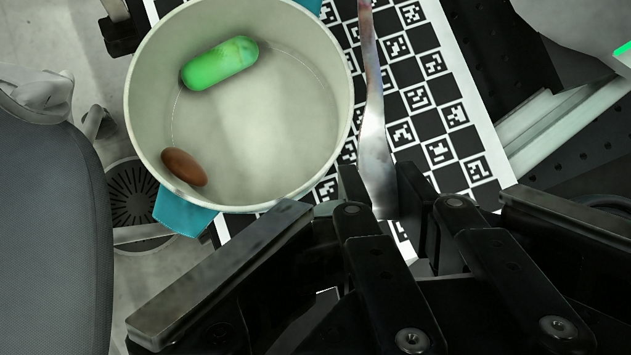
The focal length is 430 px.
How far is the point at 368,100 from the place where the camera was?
0.570 ft

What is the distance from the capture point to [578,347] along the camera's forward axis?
71mm

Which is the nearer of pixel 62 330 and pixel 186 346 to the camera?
pixel 186 346

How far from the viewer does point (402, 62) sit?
305 mm

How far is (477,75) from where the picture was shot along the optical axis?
1.196ft

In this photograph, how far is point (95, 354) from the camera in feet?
1.715

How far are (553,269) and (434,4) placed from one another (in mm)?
242

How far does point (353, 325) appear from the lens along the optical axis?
3.43 inches

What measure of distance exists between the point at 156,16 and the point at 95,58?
0.977m

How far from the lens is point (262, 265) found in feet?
0.343

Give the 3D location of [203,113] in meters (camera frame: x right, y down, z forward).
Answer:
(-0.075, -0.043, 0.291)

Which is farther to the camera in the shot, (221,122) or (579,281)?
(221,122)

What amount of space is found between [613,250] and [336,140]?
19.5 centimetres

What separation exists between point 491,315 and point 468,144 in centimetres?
22.6

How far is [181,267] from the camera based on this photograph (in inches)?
42.10

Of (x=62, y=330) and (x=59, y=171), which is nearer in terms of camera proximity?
(x=62, y=330)

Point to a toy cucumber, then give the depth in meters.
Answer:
(205, 74), 0.277 meters

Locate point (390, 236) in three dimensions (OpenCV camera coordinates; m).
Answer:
(0.018, 0.014, 0.105)
